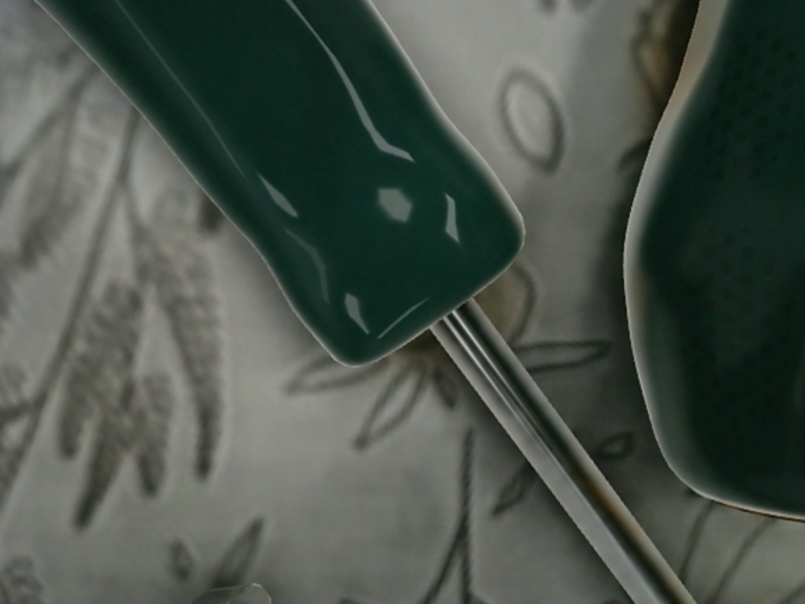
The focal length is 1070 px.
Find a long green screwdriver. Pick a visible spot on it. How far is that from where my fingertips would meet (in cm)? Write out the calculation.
Where the fingertips would meet: at (578, 579), depth ≈ 10.1 cm
Long green screwdriver: at (263, 67), depth ≈ 8.3 cm
Ahead = object depth − fingertip depth = 8.3 − 10.1 = -1.8 cm
Right of the fingertips ≈ -2.7 cm
Down from the fingertips ≈ -4.4 cm
Distance = √(ahead² + right² + down²) = √((-1.8)² + (-2.7)² + (-4.4)²) = 5.5 cm
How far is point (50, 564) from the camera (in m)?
0.115
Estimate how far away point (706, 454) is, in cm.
8.2
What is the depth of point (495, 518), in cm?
11.3
